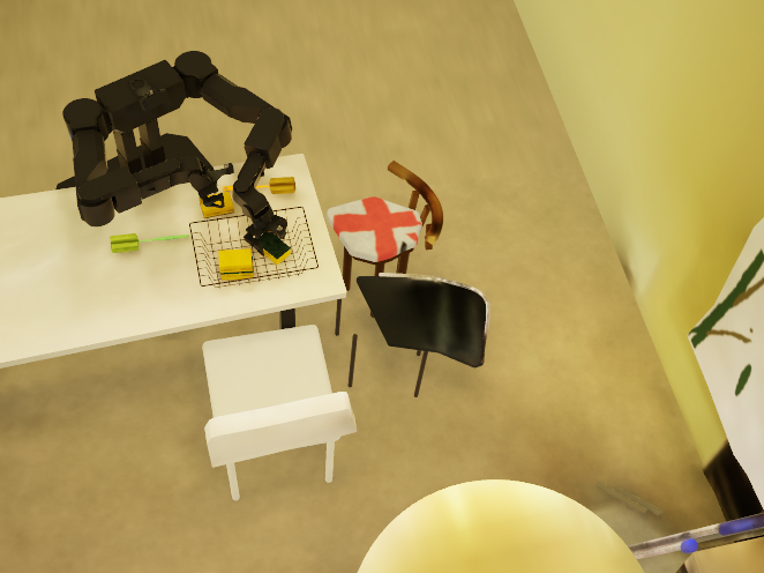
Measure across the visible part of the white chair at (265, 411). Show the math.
Physical size ≈ 42.7 cm
Endpoints: (207, 423), (348, 396)
Size in pixels = √((348 - 207)² + (423 - 396)²) = 144 px
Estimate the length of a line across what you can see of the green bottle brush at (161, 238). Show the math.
Physical size ≈ 24.5 cm
Endpoints: (110, 244), (189, 235)
Size in pixels = √((189 - 110)² + (244 - 235)²) = 80 px
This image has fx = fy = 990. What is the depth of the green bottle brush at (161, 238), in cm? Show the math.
Distance from the camera = focal length · physical size / size in pixels = 990 · 24.5 / 80 = 303.2 cm
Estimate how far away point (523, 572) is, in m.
2.07
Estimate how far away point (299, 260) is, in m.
3.25
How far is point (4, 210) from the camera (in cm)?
321.0
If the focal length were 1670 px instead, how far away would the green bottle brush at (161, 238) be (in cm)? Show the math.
Distance from the camera = focal length · physical size / size in pixels = 1670 · 24.5 / 80 = 511.4 cm
